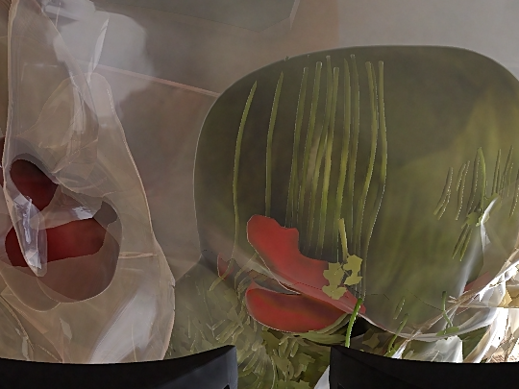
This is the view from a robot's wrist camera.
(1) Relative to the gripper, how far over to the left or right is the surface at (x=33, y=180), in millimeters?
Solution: Left by 144 mm
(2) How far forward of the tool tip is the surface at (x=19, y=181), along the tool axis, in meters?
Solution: About 0.042 m
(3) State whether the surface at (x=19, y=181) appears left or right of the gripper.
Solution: Left
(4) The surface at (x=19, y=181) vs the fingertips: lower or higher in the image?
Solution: Higher
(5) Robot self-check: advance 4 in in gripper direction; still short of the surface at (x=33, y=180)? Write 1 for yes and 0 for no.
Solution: 0
